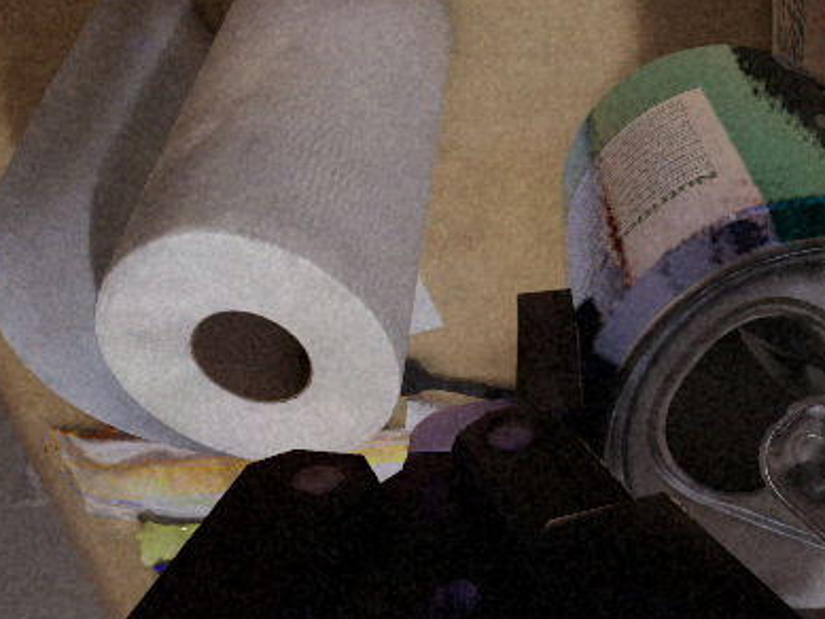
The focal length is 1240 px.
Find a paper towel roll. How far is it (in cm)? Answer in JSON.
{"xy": [177, 257], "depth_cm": 42.5}
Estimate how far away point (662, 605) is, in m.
0.088
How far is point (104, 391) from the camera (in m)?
0.484
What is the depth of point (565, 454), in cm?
11.6
